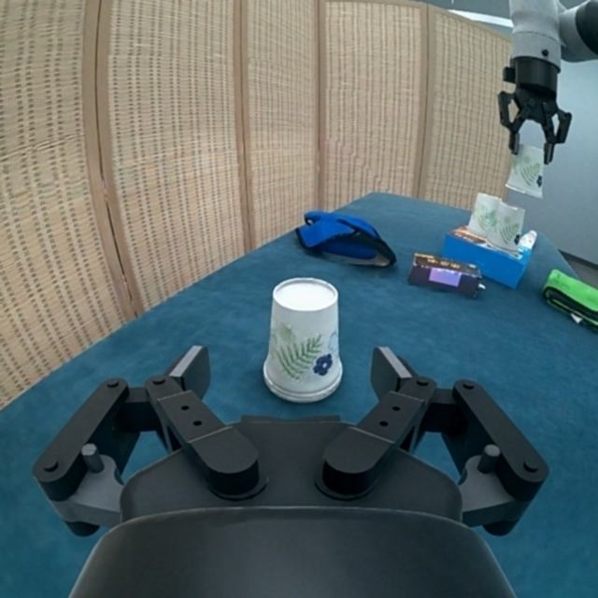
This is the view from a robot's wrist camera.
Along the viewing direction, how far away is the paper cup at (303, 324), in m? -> 0.207 meters.
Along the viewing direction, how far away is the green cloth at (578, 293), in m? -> 0.359 meters.
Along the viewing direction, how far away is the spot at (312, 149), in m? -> 1.197 meters.
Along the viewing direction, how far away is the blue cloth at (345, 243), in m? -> 0.484 meters.
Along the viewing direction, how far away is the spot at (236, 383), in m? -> 0.256 meters.
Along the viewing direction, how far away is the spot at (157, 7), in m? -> 0.398 meters.
